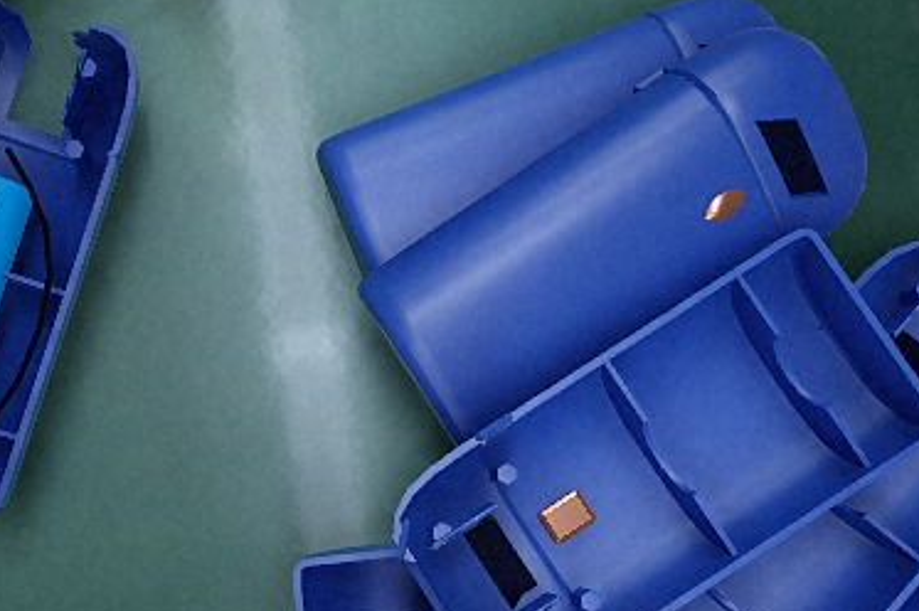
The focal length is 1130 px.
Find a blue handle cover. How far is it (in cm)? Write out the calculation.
Pixel: (582, 491)
Opposite edges: (587, 364), (727, 576)
Apparent size = sqrt((727 - 587)**2 + (576 - 364)**2) = 254 px
Physical size ~ 4.3 cm
Depth = focal length * physical size / apparent size = 1130 * 4.3 / 254 = 19.1 cm
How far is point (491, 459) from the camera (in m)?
0.20
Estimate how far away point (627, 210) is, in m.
0.20
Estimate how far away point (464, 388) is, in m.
0.20
